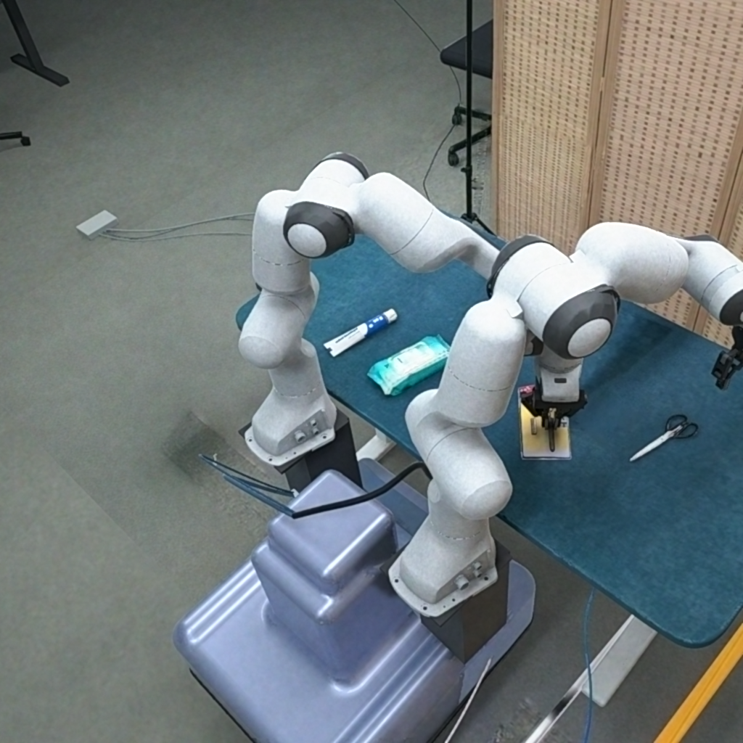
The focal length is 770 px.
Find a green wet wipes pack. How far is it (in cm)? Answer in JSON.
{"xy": [407, 374], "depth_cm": 183.9}
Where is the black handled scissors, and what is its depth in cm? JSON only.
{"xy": [643, 452], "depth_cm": 165.3}
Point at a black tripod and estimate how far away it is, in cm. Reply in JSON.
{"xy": [469, 215], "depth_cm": 286.8}
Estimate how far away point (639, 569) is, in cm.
147.9
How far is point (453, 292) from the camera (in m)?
2.069
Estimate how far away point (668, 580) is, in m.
1.459
